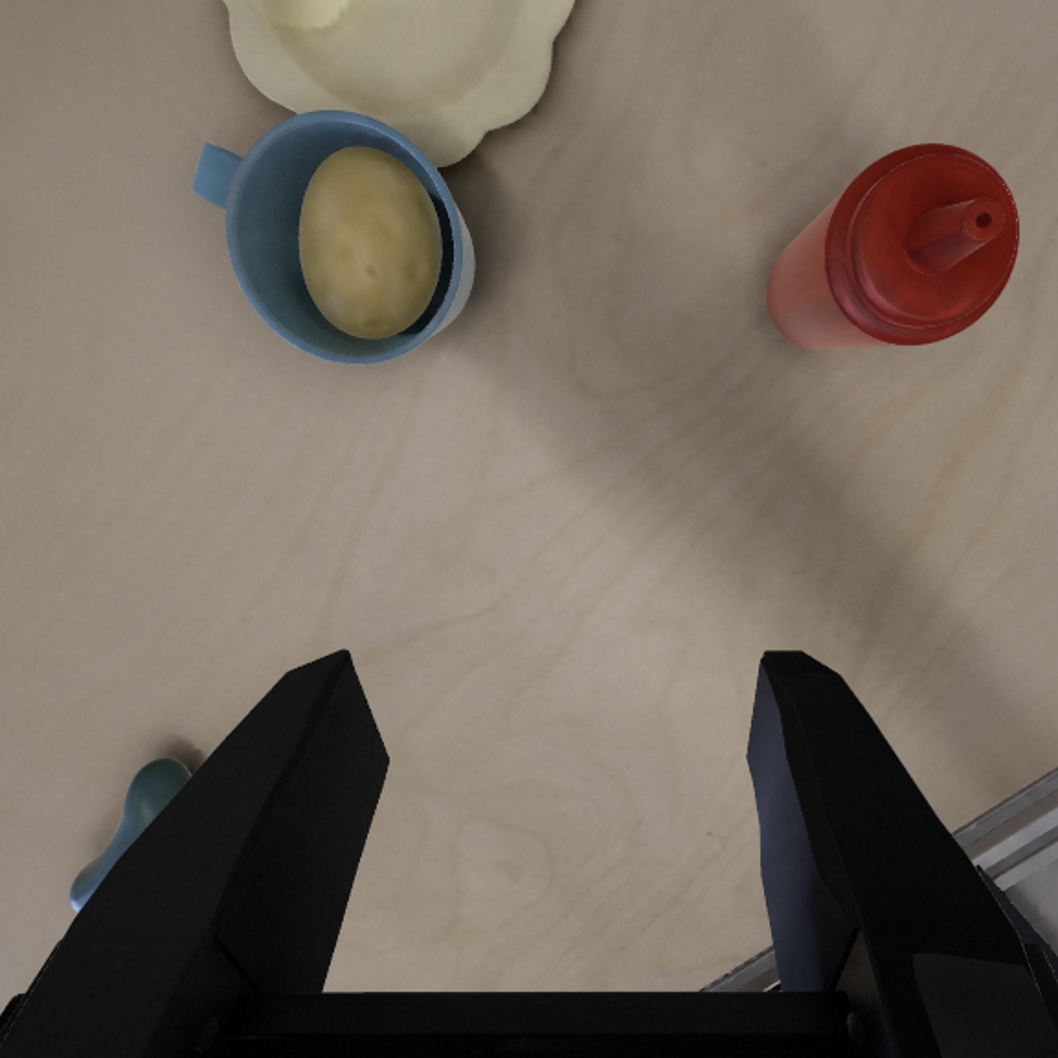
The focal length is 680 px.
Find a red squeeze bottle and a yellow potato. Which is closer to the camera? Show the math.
Red squeeze bottle: at (832, 292), depth ≈ 12.5 cm
Yellow potato: at (370, 223), depth ≈ 16.5 cm
Comparison: 12.5 < 16.5
Answer: red squeeze bottle
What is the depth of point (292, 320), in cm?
17.7
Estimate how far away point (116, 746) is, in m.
0.25
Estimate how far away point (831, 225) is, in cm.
12.2
